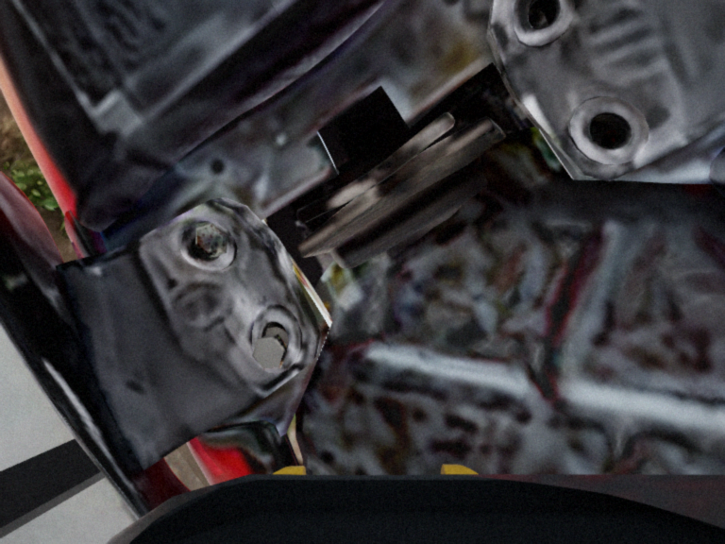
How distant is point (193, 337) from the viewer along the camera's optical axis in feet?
0.606

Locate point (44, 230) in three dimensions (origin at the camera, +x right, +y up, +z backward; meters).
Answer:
(-0.102, 0.013, -0.189)

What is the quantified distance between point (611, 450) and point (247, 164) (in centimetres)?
15.0

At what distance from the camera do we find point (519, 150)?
0.611 ft

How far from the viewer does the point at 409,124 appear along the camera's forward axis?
0.175 meters

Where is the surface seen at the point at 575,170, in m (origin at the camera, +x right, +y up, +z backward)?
(0.061, 0.029, -0.168)

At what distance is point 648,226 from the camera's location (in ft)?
0.618

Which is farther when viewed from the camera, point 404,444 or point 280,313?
point 404,444

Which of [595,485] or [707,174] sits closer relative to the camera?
[595,485]

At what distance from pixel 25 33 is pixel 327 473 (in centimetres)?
17.4

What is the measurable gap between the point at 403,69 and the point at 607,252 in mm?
90

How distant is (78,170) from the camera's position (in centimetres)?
18.0

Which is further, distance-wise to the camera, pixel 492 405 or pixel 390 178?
pixel 492 405

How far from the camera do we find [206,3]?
15.6cm

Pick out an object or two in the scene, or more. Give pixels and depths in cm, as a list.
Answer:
- bolt (277, 349): 17.8 cm

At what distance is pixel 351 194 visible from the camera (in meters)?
0.182

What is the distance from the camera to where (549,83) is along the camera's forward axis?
0.521ft

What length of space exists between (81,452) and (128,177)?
490 mm
